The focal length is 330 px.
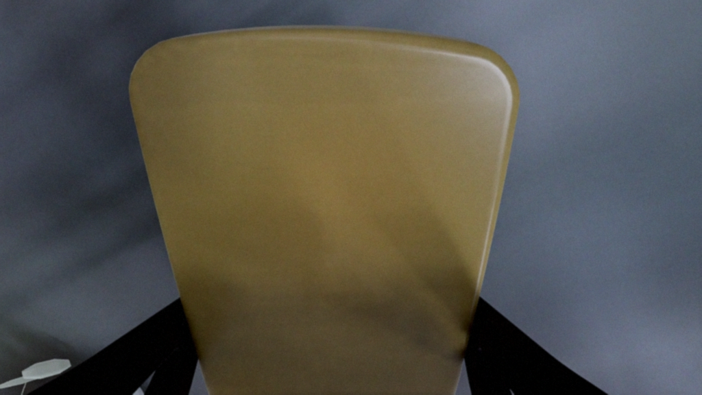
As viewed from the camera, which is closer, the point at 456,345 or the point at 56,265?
the point at 456,345

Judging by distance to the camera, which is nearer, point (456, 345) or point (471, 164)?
point (471, 164)

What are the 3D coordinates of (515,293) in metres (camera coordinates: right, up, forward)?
(0.091, -0.053, 0.185)

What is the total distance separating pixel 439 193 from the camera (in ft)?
0.227

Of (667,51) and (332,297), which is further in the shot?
(667,51)

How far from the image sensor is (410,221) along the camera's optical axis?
0.073 meters

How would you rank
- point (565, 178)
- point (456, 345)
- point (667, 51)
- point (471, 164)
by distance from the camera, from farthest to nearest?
point (565, 178) → point (667, 51) → point (456, 345) → point (471, 164)

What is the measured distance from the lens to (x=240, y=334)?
9.0 centimetres

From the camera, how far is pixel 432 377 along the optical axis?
0.100 m

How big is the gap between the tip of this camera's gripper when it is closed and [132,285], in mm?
136

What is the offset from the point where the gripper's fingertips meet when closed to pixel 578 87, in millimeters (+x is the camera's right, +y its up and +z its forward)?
(93, 75, 27)

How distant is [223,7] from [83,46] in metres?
0.053

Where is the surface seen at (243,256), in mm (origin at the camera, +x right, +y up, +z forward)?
(-25, -14, 77)

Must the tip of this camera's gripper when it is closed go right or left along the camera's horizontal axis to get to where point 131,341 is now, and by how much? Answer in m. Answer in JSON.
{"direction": "left", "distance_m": 0.042}

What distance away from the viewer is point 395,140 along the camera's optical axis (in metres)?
0.064

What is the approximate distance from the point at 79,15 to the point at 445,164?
13.4 cm

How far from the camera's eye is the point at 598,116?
0.135m

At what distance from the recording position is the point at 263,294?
0.083 m

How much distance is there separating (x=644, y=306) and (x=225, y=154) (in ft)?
0.791

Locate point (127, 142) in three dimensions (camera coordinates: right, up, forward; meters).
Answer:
(-0.092, 0.023, 0.138)

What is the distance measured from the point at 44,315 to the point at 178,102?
21.0cm

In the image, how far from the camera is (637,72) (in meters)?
0.126

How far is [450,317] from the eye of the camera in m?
0.087

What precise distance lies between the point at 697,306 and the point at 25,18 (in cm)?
34.3

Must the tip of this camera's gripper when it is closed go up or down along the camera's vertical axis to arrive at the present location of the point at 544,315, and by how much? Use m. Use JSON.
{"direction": "down", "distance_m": 0.035}

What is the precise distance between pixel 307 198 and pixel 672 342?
0.267 meters

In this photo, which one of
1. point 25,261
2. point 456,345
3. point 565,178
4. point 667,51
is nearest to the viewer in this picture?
point 456,345
